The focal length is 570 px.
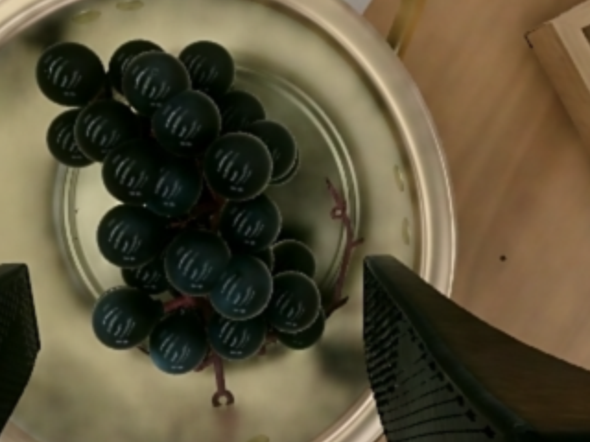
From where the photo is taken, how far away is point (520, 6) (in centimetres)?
21.2

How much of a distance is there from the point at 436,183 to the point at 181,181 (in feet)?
0.245

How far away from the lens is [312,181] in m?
0.225

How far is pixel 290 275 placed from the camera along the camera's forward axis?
198mm

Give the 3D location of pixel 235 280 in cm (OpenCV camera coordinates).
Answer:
(-1.8, 1.7, 17.2)

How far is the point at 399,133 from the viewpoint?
15.6 cm

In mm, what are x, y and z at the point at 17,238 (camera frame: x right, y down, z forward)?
(-103, 6, 211)

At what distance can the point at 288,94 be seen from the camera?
22.0 centimetres

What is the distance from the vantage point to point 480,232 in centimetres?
22.6

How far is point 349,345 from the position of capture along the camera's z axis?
197mm

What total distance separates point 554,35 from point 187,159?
0.437 feet

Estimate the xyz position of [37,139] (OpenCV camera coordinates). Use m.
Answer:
(-0.096, -0.031, 0.209)

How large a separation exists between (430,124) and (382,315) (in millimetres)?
69

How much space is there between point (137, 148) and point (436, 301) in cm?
10.8

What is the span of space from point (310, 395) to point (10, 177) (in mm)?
130

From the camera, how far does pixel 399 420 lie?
98 millimetres

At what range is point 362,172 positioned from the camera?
220 mm
